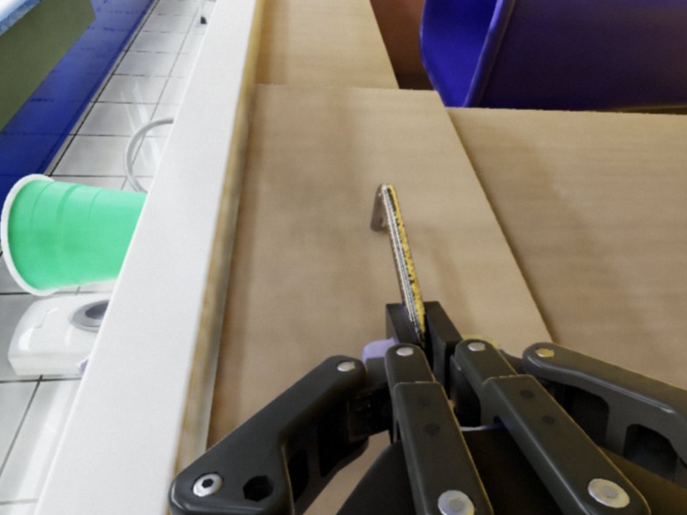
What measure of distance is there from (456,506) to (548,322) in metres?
0.177

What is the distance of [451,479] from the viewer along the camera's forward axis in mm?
72

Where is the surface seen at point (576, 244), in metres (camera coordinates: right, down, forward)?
(0.147, -0.008, 0.260)

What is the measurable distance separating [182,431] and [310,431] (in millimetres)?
64

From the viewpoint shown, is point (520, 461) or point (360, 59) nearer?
point (520, 461)

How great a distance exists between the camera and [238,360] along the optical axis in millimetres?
176

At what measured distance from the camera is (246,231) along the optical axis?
0.227 m

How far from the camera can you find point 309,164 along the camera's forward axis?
270 mm

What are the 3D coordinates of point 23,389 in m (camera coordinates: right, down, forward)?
(-0.584, 0.241, 0.766)

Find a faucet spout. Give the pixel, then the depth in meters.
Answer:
(146, 129), 0.997 meters

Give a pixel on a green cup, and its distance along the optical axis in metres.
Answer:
(54, 218), 0.288 metres

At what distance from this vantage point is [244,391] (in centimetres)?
16.8

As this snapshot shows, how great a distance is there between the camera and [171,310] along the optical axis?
0.170 metres

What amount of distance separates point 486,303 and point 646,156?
24.2cm

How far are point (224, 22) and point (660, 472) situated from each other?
417 mm

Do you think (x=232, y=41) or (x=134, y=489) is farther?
(x=232, y=41)

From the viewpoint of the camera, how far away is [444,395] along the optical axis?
0.095 m

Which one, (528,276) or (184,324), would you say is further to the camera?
(528,276)

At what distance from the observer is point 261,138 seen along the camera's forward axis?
0.939 feet
